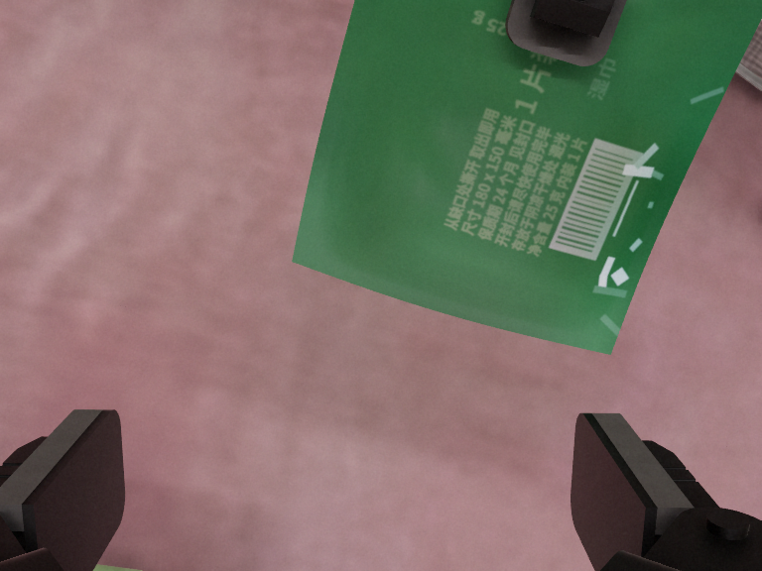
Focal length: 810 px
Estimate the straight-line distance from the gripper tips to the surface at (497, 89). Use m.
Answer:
0.085
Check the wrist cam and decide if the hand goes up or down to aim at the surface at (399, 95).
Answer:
up
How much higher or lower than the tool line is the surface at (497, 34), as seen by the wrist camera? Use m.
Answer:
up: 0.077
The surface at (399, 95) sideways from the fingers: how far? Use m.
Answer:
right: 0.010
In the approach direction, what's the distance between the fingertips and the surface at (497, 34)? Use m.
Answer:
0.041
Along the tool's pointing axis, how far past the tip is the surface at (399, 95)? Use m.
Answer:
0.046
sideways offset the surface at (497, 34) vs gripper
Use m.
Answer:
right: 0.031
